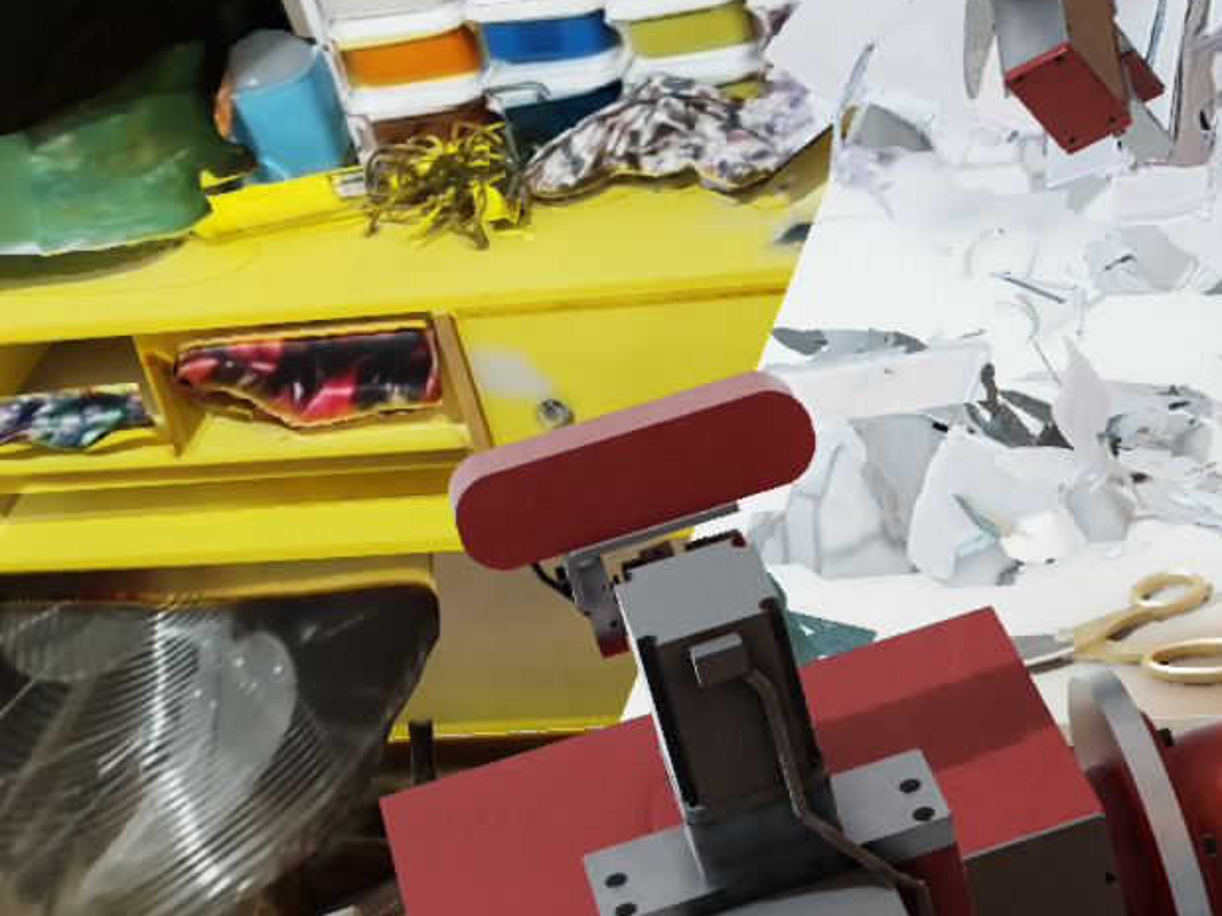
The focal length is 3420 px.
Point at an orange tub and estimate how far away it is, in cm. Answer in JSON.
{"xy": [458, 46], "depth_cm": 283.6}
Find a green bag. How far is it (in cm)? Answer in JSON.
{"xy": [160, 164], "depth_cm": 283.1}
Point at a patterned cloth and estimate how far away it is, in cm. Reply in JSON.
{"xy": [774, 121], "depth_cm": 275.3}
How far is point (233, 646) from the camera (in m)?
3.04
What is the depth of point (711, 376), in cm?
274.9
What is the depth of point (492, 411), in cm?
280.3
